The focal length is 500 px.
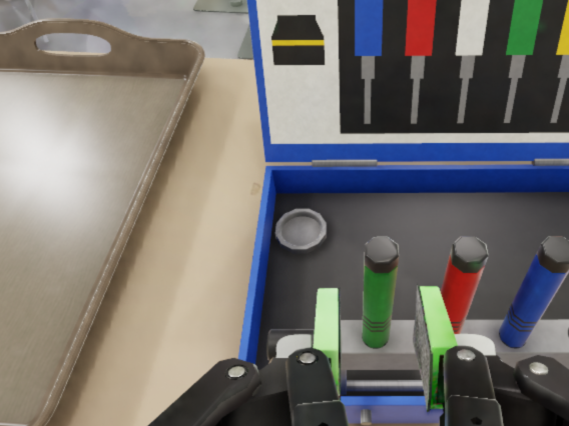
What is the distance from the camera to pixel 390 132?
361 mm

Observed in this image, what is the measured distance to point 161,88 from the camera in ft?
1.69

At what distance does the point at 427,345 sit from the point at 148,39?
46.3 centimetres

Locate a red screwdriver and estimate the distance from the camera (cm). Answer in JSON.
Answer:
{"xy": [470, 267], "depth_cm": 18.2}

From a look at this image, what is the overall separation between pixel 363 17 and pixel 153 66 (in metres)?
0.28

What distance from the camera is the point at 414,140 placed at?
1.189 feet

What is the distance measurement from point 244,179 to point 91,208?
0.12m

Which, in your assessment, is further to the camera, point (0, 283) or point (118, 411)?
point (0, 283)

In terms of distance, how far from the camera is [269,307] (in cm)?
34.7

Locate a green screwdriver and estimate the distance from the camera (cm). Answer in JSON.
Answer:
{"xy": [388, 251], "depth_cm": 18.7}

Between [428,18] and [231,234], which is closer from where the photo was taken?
[428,18]

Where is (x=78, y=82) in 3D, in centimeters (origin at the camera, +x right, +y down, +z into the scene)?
(-20.5, -13.3, 53.4)

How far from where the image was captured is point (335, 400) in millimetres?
118

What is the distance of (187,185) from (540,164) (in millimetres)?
286

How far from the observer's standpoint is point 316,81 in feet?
1.14

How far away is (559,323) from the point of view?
9.32 inches

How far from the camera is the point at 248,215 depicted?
0.41 meters

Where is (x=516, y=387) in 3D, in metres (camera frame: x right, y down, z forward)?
(0.062, 0.046, 0.127)

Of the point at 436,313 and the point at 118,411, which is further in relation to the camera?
the point at 118,411
